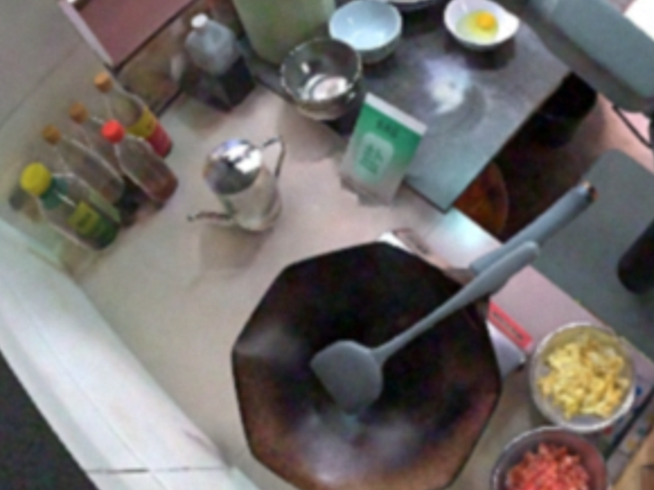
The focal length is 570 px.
depth from camera for pixel x=616, y=283
a) 362 cm
b) 595 cm
c) 220 cm
d) 134 cm
-> d
Between the wok at x=456, y=378 and pixel x=50, y=242, what's the distance?
a) 37 cm
b) 57 cm
c) 86 cm
d) 131 cm
-> c
What's the length of the vector from pixel x=98, y=12 to pixel x=341, y=378?
a) 141 cm
b) 88 cm
-> b
I'm trying to tell which is farther from the camera, pixel x=98, y=12 or the wok at x=456, y=378.
a) pixel x=98, y=12
b) the wok at x=456, y=378
-> a
What distance is there between pixel x=147, y=394 and pixel x=616, y=283?
a) 115 cm
b) 64 cm
-> a
